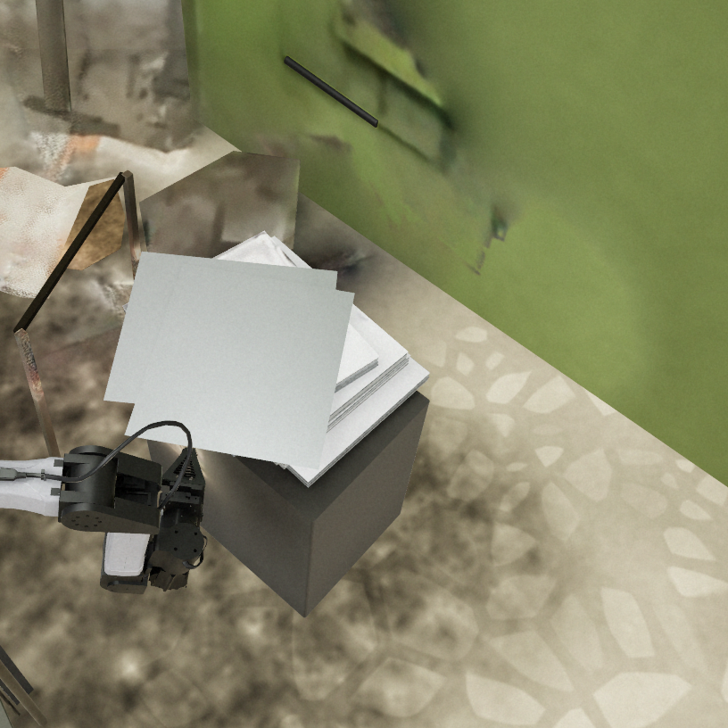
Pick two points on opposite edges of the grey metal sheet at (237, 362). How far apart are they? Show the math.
Real size ≈ 32.4 cm
Endpoints: (154, 348), (337, 381)
Size in pixels = √((337 - 154)² + (381 - 348)²) = 186 px
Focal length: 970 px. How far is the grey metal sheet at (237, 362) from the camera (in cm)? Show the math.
Depth = focal length · real size / size in pixels = 970 · 32.4 / 186 = 169.0 cm
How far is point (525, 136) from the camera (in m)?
2.049
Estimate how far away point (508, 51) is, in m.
1.937
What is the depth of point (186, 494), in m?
1.483
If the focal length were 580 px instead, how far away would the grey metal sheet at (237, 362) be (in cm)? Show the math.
Depth = focal length · real size / size in pixels = 580 · 32.4 / 186 = 101.0 cm
